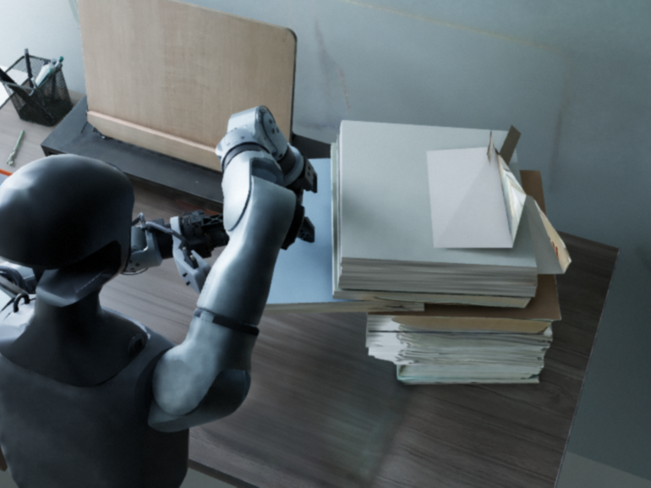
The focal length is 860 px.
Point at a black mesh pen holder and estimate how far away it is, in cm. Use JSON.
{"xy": [41, 104], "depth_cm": 155.2}
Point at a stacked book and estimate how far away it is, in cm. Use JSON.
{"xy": [379, 296], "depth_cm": 110.7}
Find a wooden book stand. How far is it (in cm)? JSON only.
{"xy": [164, 100], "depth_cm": 138.7}
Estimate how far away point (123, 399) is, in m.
0.844
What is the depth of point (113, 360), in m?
0.853
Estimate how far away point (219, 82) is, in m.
1.327
